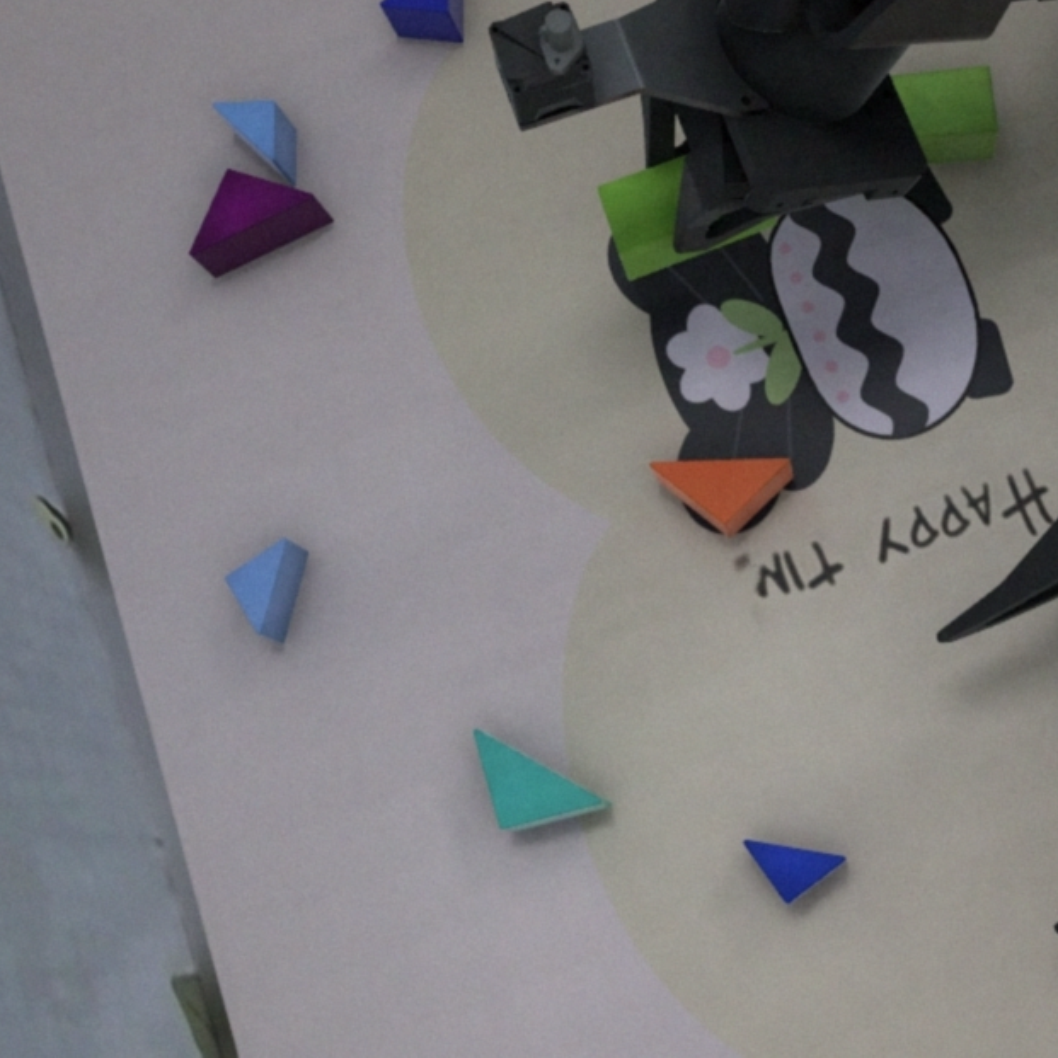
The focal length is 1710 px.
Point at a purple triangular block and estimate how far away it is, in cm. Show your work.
Pixel: (246, 200)
Edge pixels: (228, 168), (269, 252)
Apparent span = √((269 - 228)² + (252 - 168)²) = 93 px
Real span ≈ 3.8 cm
Distance from the camera = focal length · real span / apparent span = 1710 · 3.8 / 93 = 69.9 cm
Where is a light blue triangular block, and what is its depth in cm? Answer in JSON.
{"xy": [273, 585], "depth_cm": 65.4}
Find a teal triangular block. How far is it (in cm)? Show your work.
Pixel: (518, 772)
Edge pixels: (508, 829), (545, 763)
Apparent span = √((545 - 508)² + (829 - 763)²) = 76 px
Real span ≈ 2.7 cm
Distance from the camera = focal length · real span / apparent span = 1710 · 2.7 / 76 = 60.8 cm
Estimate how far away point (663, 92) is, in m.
0.520
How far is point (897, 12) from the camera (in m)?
0.477
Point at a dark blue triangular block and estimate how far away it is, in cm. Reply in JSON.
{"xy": [803, 869], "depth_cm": 61.2}
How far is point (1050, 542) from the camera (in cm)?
54.6
